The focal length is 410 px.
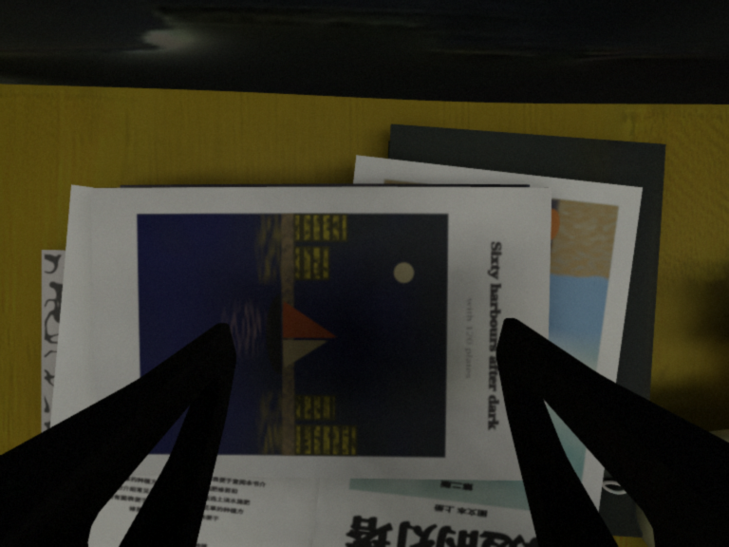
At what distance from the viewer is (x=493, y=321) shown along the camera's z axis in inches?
8.29

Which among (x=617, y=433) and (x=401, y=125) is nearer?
(x=617, y=433)

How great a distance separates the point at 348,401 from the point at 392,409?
23 millimetres

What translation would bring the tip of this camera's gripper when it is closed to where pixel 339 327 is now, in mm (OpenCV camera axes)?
(-13, 9, 95)

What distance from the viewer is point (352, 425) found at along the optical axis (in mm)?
214

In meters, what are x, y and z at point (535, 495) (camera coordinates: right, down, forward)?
(0.039, 0.050, 0.094)

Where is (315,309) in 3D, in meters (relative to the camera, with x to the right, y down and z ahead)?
(-0.025, 0.018, 0.211)

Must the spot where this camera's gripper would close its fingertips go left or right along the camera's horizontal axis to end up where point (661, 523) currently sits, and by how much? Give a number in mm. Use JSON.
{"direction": "right", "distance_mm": 40}

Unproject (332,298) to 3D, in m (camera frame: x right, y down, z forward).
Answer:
(-0.016, 0.013, 0.211)

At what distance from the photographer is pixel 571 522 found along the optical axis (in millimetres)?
88

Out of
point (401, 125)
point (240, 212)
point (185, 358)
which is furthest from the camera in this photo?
point (401, 125)

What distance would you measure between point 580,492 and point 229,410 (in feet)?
0.563

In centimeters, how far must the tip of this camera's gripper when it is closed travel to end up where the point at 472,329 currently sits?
11.0

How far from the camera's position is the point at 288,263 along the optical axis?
210mm

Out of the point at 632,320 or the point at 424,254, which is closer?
the point at 424,254

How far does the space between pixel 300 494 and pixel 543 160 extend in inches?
10.22

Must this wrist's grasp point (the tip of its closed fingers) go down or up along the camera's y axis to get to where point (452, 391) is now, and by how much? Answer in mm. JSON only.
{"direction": "down", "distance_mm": 43}

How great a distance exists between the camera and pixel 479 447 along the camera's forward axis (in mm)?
213

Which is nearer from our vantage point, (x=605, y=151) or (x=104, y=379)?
(x=104, y=379)

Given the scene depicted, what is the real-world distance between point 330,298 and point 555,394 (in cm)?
14.0

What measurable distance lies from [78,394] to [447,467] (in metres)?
0.216

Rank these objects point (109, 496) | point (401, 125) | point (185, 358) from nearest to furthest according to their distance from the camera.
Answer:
1. point (109, 496)
2. point (185, 358)
3. point (401, 125)

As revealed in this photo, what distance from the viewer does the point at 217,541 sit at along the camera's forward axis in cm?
24.7

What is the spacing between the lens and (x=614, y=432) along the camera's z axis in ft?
0.214

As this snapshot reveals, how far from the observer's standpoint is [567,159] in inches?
10.66

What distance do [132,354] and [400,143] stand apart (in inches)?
7.86

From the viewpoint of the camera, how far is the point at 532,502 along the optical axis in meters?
0.096
